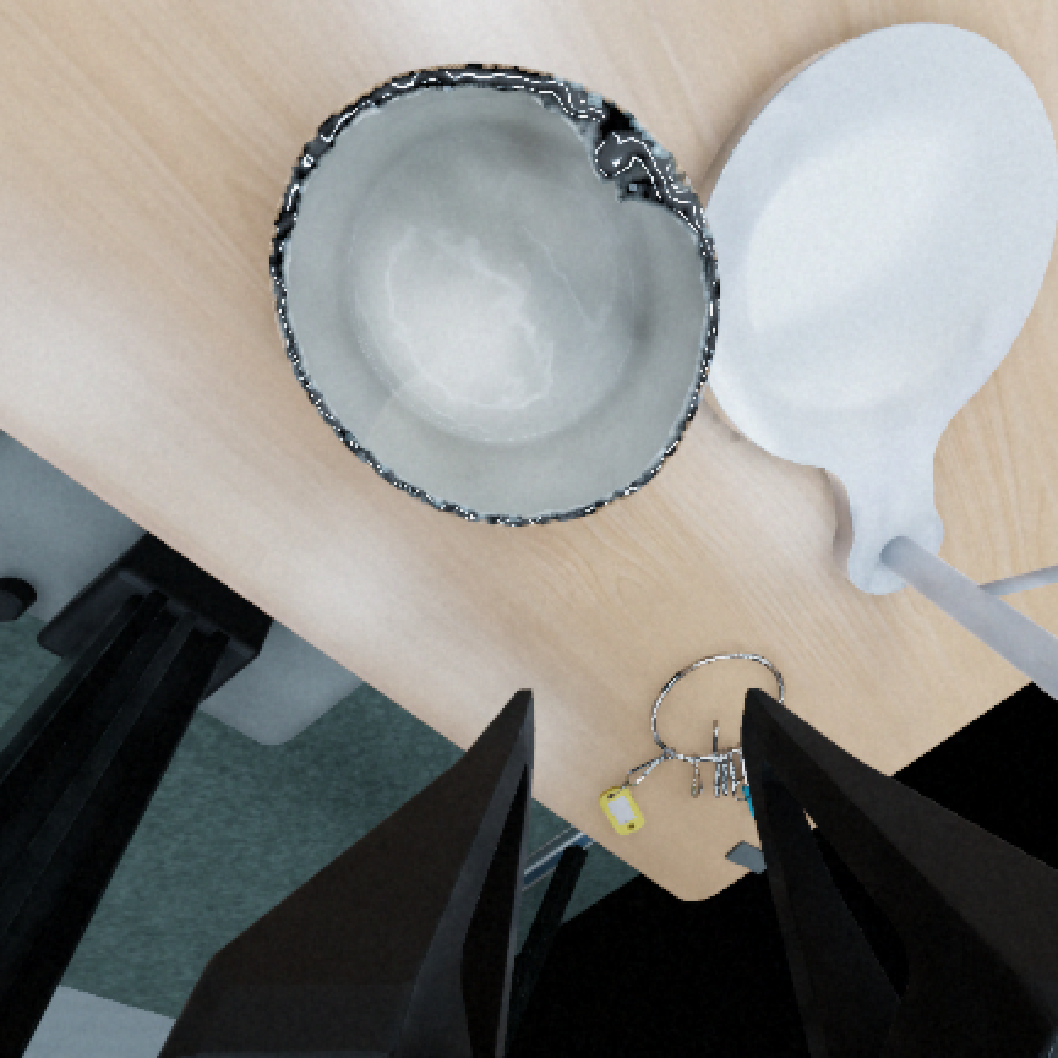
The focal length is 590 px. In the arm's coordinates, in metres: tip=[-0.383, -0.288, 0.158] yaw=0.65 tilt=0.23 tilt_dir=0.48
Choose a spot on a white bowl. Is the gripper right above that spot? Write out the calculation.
White bowl: at (481, 211)
Going straight down, the gripper lands at: (558, 518)
Gap right in the image ~ -0.016 m
Gap up in the image ~ 0.096 m
Image right, in the arm's axes = (cos(yaw), sin(yaw)) = (cos(0.65), sin(0.65)) = (0.796, 0.605)
Image up, in the arm's axes = (-sin(yaw), cos(yaw)) = (-0.605, 0.796)
Move = gap right * image right + gap up * image up = -0.016 * (0.796, 0.605) + 0.096 * (-0.605, 0.796) = (-0.071, 0.067) m
New position = tip + move = (-0.383, -0.288) + (-0.071, 0.067) = (-0.454, -0.221) m
Length of the move = sqrt((-0.071)**2 + 0.067**2) = 0.098 m
Lined up (within 0.02 m)? 0.098 >= 0.02, so no
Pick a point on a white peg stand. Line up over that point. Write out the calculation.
White peg stand: at (882, 194)
Going straight down, the gripper lands at: (558, 518)
Gap right in the image ~ 0.144 m
Gap up in the image ~ 0.103 m
Image right, in the arm's axes = (cos(yaw), sin(yaw)) = (cos(0.65), sin(0.65)) = (0.796, 0.605)
Image up, in the arm's axes = (-sin(yaw), cos(yaw)) = (-0.605, 0.796)
Move = gap right * image right + gap up * image up = 0.144 * (0.796, 0.605) + 0.103 * (-0.605, 0.796) = (0.052, 0.169) m
New position = tip + move = (-0.383, -0.288) + (0.052, 0.169) = (-0.331, -0.119) m
Length of the move = sqrt(0.052**2 + 0.169**2) = 0.177 m
Already lined up (within 0.02 m)? 0.177 >= 0.02, so no
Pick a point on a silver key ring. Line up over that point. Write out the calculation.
Silver key ring: at (623, 816)
Going straight down, the gripper lands at: (558, 518)
Gap right in the image ~ 0.049 m
Gap up in the image ~ -0.261 m
Image right, in the arm's axes = (cos(yaw), sin(yaw)) = (cos(0.65), sin(0.65)) = (0.796, 0.605)
Image up, in the arm's axes = (-sin(yaw), cos(yaw)) = (-0.605, 0.796)
Move = gap right * image right + gap up * image up = 0.049 * (0.796, 0.605) + (-0.261) * (-0.605, 0.796) = (0.197, -0.178) m
New position = tip + move = (-0.383, -0.288) + (0.197, -0.178) = (-0.186, -0.466) m
Length of the move = sqrt(0.197**2 + (-0.178)**2) = 0.266 m
Already lined up (within 0.02 m)? 0.266 >= 0.02, so no
